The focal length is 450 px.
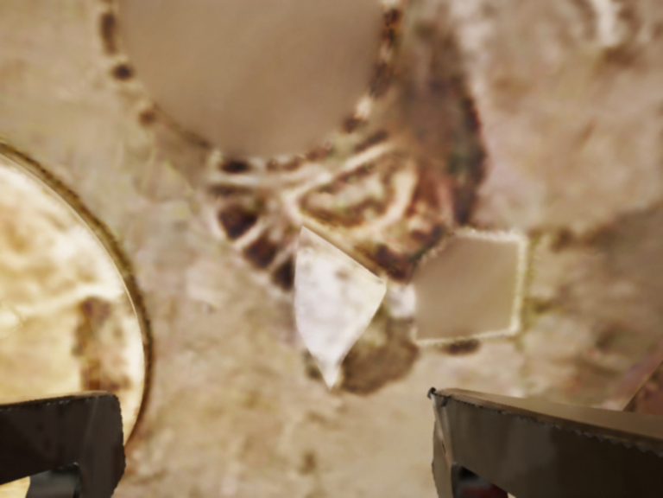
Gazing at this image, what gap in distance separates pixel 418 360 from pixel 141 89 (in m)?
0.124

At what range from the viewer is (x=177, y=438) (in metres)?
0.174

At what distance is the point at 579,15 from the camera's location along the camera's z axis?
12.1 centimetres

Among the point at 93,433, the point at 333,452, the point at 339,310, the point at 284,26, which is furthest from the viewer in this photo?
the point at 333,452

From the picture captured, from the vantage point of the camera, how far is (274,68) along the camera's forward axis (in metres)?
0.136

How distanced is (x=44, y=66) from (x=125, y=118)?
0.087 ft

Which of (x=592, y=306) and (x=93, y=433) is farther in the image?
(x=592, y=306)

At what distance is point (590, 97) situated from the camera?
0.127 meters

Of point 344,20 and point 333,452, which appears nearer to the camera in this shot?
point 344,20

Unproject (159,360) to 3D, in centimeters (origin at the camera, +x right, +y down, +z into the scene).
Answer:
(-6.2, 4.0, 16.5)

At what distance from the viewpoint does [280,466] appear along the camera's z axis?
17.5 centimetres

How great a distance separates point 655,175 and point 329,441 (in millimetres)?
139

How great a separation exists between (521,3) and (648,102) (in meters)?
0.045

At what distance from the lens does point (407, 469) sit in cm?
17.1

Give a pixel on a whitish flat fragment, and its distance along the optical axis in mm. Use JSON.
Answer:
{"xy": [331, 275], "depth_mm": 148}

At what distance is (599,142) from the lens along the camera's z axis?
13.1cm

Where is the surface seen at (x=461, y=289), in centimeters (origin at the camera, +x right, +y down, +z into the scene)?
(4.3, 1.3, 15.1)

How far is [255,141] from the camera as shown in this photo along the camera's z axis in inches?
5.75
